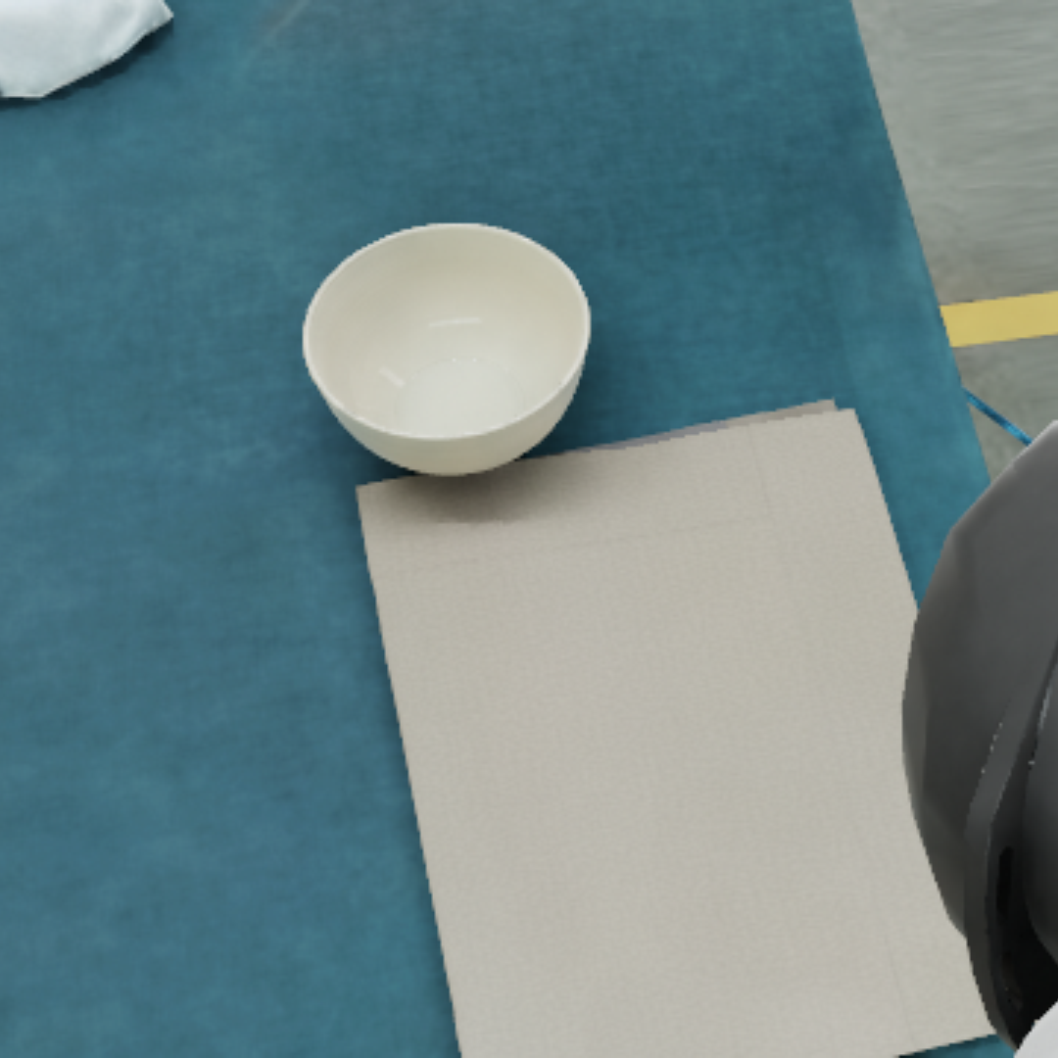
the cream bowl @ x=451, y=351 width (real) ... 11.9 cm
